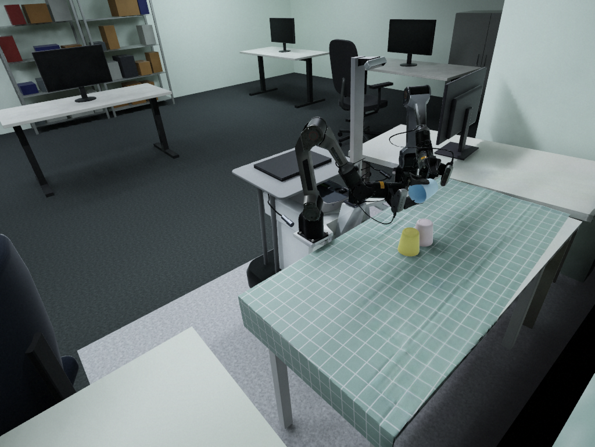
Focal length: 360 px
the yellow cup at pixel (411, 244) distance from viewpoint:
1.27 m
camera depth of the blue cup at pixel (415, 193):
1.29 m
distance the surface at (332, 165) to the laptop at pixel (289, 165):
0.21 m
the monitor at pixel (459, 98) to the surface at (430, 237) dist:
0.89 m
